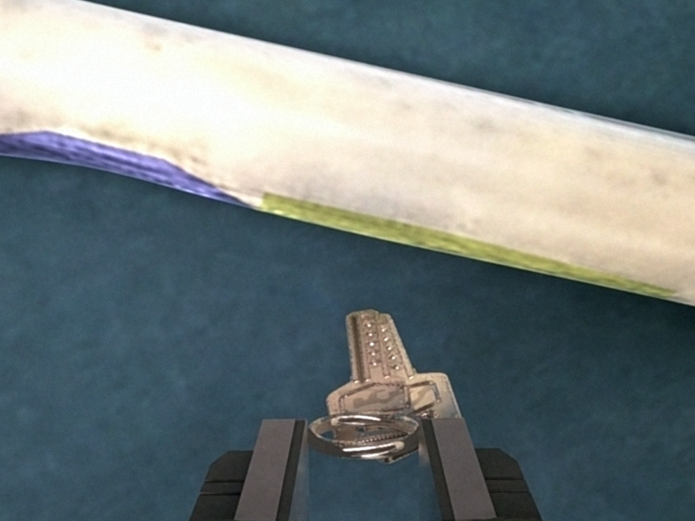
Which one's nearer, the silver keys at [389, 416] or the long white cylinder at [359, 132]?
the silver keys
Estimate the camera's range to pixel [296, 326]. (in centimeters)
24.5 cm
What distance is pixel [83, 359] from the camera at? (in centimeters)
24.5 cm
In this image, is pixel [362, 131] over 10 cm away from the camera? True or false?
true
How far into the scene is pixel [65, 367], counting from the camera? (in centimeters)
24.5 cm
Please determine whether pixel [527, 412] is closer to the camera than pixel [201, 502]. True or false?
false
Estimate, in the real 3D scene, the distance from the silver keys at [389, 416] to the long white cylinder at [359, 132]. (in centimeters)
6.7 cm
